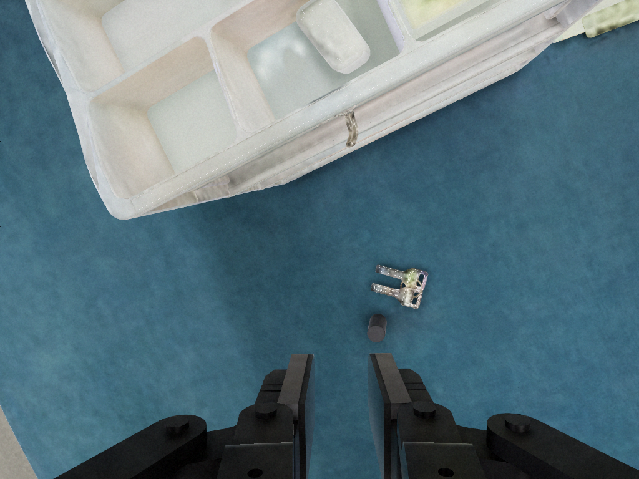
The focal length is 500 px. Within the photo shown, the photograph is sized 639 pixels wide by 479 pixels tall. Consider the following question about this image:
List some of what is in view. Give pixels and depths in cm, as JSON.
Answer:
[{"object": "small silver keys", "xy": [412, 277], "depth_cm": 41.6}]

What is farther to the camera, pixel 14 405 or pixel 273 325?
pixel 14 405

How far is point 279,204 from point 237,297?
9.5 centimetres

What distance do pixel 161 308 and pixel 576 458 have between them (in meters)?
0.425

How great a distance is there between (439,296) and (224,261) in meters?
0.191

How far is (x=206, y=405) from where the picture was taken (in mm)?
479

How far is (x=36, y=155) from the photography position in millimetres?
459

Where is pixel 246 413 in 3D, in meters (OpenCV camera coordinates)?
(-0.016, 0.039, 0.111)

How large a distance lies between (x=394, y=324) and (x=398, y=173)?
0.130 m

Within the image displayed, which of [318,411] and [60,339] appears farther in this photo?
[60,339]

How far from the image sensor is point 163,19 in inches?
9.04

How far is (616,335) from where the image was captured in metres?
0.400

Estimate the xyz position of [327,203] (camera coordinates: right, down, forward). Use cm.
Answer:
(0.7, -3.0, 42.0)

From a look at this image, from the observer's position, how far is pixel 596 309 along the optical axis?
1.308 ft

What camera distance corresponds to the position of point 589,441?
421mm

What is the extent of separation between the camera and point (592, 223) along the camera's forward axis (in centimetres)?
38.7

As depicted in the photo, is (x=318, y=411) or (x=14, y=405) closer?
(x=318, y=411)

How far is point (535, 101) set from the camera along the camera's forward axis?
37.7 centimetres
